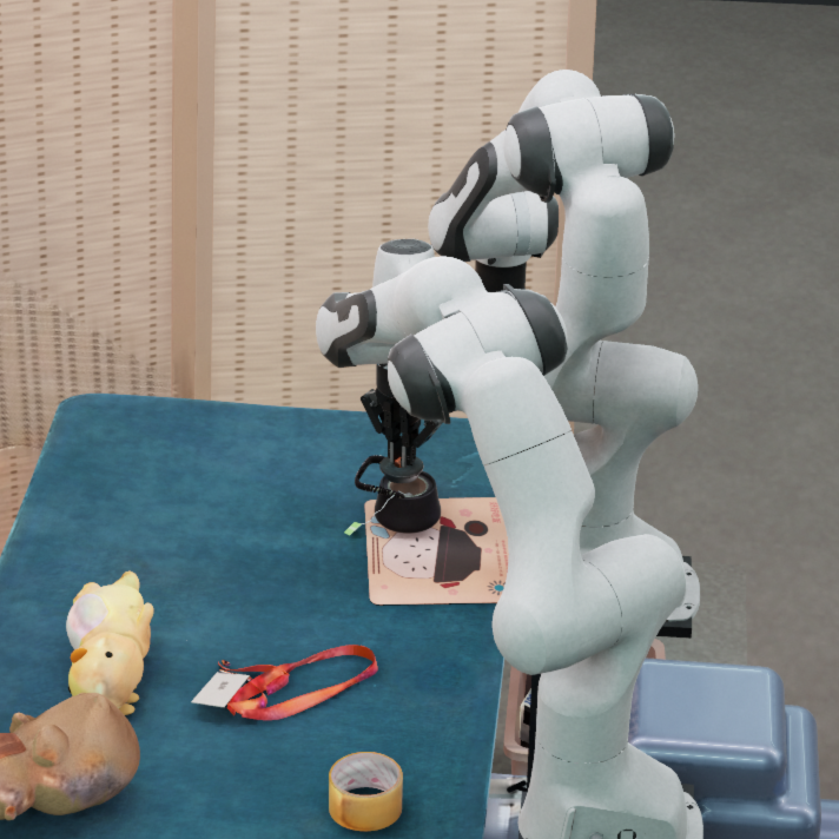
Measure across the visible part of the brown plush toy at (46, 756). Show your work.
Real size ~ 12.4 cm
Opposite edges: (34, 717), (65, 814)
Size in pixels = sqrt((65 - 34)**2 + (814 - 717)**2) = 102 px
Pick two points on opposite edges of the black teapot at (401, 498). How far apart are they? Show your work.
Real size ~ 13.3 cm
Opposite edges: (354, 481), (440, 513)
Size in pixels = sqrt((440 - 354)**2 + (513 - 481)**2) = 92 px
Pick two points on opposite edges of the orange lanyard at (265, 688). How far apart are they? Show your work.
Real size ~ 24.7 cm
Opposite edges: (194, 698), (375, 673)
Size in pixels = sqrt((375 - 194)**2 + (698 - 673)**2) = 183 px
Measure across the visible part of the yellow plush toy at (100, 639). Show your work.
Real size ~ 10.9 cm
Opposite edges: (68, 636), (149, 645)
Size in pixels = sqrt((149 - 68)**2 + (645 - 636)**2) = 81 px
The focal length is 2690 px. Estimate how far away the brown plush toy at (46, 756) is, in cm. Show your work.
Distance from the camera = focal length * real size / size in pixels = 2690 * 12.4 / 102 = 327.0 cm
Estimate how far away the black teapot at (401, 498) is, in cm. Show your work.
Distance from the camera = focal length * real size / size in pixels = 2690 * 13.3 / 92 = 388.9 cm
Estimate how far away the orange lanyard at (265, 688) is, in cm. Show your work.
Distance from the camera = focal length * real size / size in pixels = 2690 * 24.7 / 183 = 363.1 cm
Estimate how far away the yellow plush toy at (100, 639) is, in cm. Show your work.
Distance from the camera = focal length * real size / size in pixels = 2690 * 10.9 / 81 = 362.0 cm
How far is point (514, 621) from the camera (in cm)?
304.0
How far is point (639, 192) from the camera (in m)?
3.380
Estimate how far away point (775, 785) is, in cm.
339.9
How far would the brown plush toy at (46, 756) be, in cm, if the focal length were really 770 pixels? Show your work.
Distance from the camera = focal length * real size / size in pixels = 770 * 12.4 / 102 = 93.6 cm
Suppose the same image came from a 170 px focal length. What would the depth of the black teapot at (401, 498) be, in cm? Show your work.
Distance from the camera = focal length * real size / size in pixels = 170 * 13.3 / 92 = 24.6 cm
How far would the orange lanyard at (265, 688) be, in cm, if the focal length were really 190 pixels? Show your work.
Distance from the camera = focal length * real size / size in pixels = 190 * 24.7 / 183 = 25.6 cm
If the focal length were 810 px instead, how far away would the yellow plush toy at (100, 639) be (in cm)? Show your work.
Distance from the camera = focal length * real size / size in pixels = 810 * 10.9 / 81 = 109.0 cm
